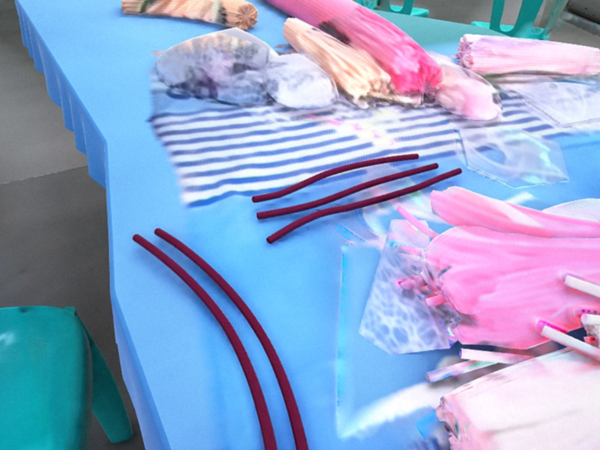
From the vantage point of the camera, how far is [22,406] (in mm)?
683

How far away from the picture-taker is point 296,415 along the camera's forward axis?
0.311m

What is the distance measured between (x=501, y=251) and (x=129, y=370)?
12.45 inches

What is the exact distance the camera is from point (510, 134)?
0.696 meters

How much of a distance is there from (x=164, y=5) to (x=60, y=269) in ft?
2.794

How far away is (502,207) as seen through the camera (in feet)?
1.238

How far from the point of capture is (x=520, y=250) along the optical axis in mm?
349

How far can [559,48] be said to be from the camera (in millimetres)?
908

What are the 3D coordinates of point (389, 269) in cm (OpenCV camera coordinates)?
(8.3, 4.2, 43.3)

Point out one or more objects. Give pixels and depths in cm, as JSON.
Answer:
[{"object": "translucent wrapper", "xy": [540, 164], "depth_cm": 61.9}, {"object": "thin dark red strand", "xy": [233, 339], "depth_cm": 36.0}]

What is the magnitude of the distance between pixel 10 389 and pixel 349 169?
0.590 meters

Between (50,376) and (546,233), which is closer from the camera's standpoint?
(546,233)

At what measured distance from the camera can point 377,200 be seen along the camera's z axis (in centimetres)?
52.9

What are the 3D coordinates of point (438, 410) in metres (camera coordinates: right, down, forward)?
(0.092, 0.123, 0.306)

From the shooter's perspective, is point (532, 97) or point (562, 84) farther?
point (562, 84)

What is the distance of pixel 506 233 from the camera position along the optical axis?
0.368 m

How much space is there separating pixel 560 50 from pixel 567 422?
870 mm

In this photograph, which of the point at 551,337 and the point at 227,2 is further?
the point at 227,2
